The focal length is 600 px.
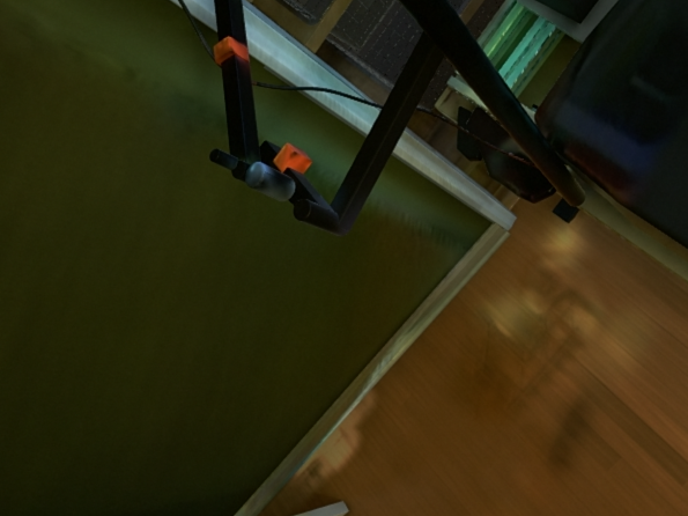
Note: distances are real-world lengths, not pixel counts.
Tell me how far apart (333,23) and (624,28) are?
2.103 ft

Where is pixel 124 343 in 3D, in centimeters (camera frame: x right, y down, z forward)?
(-41.9, 16.6, 120.1)

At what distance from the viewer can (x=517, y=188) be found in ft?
3.19

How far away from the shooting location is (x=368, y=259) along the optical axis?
152.0cm

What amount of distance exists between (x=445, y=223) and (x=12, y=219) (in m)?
1.05

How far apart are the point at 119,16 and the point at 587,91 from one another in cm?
61.1

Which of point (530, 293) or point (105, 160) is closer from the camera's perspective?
point (105, 160)

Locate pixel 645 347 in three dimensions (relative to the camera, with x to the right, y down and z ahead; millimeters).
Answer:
(843, 249, 1583)

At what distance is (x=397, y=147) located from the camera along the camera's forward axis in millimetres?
1261

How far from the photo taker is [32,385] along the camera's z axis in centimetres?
113.8

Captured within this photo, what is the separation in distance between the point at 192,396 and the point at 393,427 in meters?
0.76

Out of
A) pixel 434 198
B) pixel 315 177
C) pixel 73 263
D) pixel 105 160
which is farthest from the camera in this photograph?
pixel 434 198

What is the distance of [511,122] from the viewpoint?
2.171ft

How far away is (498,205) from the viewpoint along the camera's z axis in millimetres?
1732

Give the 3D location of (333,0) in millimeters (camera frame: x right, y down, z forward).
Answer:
(-16, -513, 1227)

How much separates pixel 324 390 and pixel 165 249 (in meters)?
0.94

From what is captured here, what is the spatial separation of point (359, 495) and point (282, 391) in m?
0.54

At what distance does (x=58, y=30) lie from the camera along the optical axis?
0.76 metres

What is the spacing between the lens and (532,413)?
1723 mm

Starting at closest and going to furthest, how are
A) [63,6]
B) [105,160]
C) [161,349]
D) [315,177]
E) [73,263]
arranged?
1. [63,6]
2. [105,160]
3. [73,263]
4. [315,177]
5. [161,349]

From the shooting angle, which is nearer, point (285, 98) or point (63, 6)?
point (63, 6)

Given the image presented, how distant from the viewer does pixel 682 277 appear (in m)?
0.83

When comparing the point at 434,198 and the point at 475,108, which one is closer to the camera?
the point at 475,108
